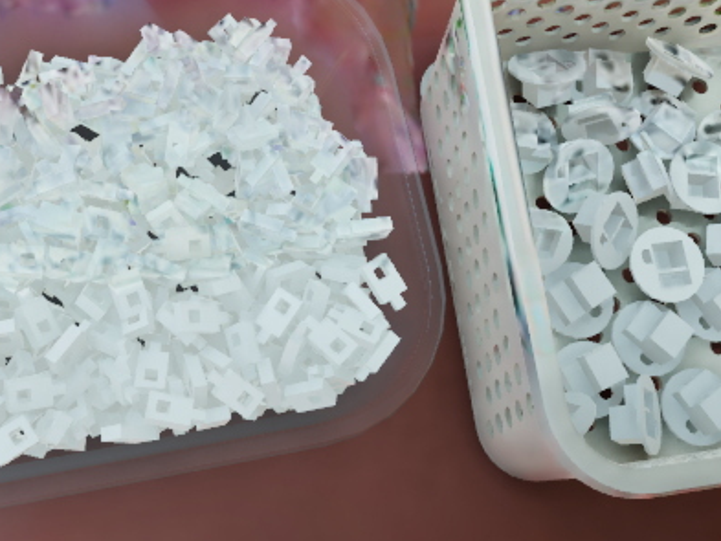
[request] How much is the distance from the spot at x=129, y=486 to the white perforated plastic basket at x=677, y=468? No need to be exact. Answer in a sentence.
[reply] The spot at x=129, y=486 and the white perforated plastic basket at x=677, y=468 are 21 cm apart.
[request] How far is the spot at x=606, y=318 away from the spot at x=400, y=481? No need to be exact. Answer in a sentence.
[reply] The real-world distance between the spot at x=606, y=318 and the spot at x=400, y=481 is approximately 12 cm.
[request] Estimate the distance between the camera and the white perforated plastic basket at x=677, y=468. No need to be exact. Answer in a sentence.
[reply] From where the picture was taken, the white perforated plastic basket at x=677, y=468 is about 41 cm away.
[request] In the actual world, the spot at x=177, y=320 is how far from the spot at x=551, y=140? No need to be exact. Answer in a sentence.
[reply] Between the spot at x=177, y=320 and the spot at x=551, y=140, the distance is 20 cm.
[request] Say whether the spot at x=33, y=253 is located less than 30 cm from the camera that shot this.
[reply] Nope
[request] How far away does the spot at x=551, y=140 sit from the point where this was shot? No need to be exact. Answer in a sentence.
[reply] Seen from the camera, the spot at x=551, y=140 lies at a depth of 56 cm.
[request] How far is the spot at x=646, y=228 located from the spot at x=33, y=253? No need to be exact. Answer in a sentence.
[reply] The segment joining the spot at x=646, y=228 and the spot at x=33, y=253 has a length of 27 cm.
